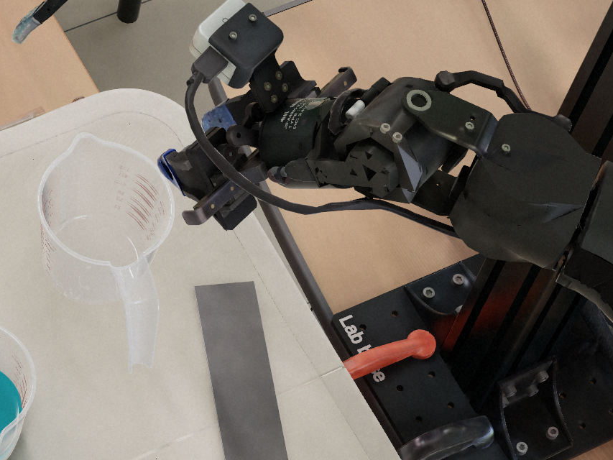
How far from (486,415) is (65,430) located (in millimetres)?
415

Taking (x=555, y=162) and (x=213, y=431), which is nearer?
(x=555, y=162)

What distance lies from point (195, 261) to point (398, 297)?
29.5cm

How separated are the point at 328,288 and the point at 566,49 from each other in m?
0.340

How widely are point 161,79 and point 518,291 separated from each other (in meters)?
1.224

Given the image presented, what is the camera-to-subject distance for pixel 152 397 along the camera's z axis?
1.597 meters

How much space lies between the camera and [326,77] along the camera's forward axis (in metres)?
2.005

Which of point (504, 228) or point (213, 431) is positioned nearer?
point (504, 228)

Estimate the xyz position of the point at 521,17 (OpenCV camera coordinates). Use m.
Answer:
(0.192, -0.190, 2.074)

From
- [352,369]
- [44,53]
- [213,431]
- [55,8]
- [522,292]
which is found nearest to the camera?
[55,8]

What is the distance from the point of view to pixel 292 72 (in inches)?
59.18

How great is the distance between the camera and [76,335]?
160.9 centimetres

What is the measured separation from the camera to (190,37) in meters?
2.911

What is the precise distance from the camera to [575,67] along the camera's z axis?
205.8 cm

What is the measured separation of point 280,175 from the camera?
1.428 meters

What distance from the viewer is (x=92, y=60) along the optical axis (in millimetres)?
2868

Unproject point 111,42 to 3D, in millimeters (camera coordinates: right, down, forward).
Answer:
(-243, -234, 2886)
